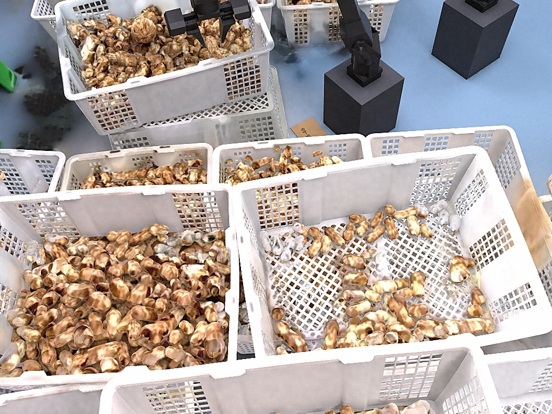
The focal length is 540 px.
Report the point-to-point distance between the white basket at 351,376 and the point at 249,136. A rough figure will do. About 91 centimeters.
Along the viewing direction, how far away is the point at 36,72? A rough figure will do. About 169 centimeters.
Could you estimate how far the white basket at 351,376 is from the camera? A rough figure will do. About 71 centimeters.
Say whether the point at 205,199 sits closer to the lens than the point at 343,363 does. No.
If I'm looking through this camera, how far away is the point at 298,131? A rough figure will do. About 150 centimeters.
Estimate the camera's range to the point at 249,136. A rough figure will do. About 150 centimeters.
Is the point at 179,259 more remote from the camera than the point at 515,359? Yes.
Tell me the distance between the point at 343,363 and the point at 515,359. A rough figure will do. About 31 centimeters.
